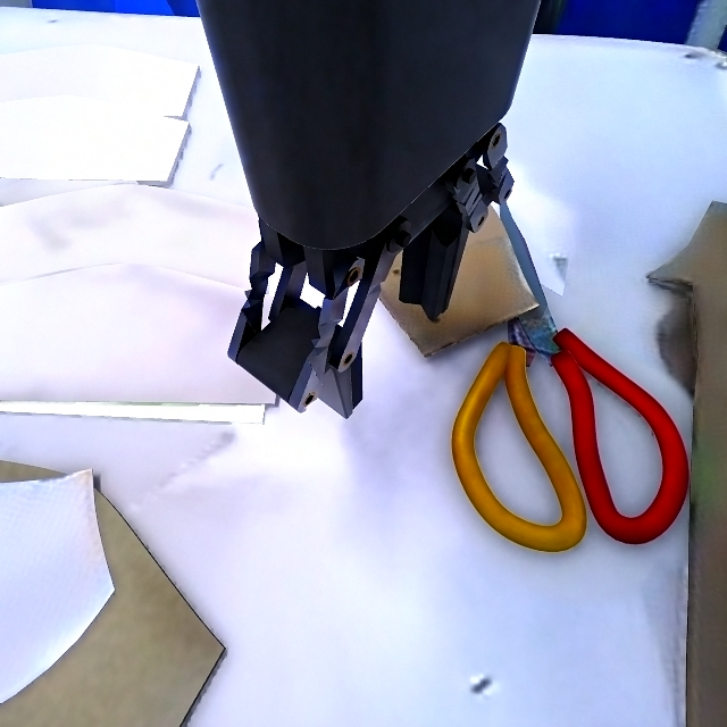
Q: Compare the depth of the spot at (0, 93) and the spot at (469, 118); which is closer to the camera?
1) the spot at (0, 93)
2) the spot at (469, 118)
A: 2
Q: From where the camera sits, does the spot at (14, 487) lie nearer than the spot at (183, 329)?
1) Yes
2) No
A: 1
Q: please estimate depth for the spot at (219, 342)
1) 48.7 centimetres
2) 29.0 centimetres
A: 2
Q: Compute the norm of the vector from the spot at (14, 487) to the spot at (51, 543).
1) 1.7 centimetres
2) 3.6 centimetres
A: 2
Q: The spot at (149, 105): more than 20 centimetres from the lens or not?
1) No
2) Yes
A: 2
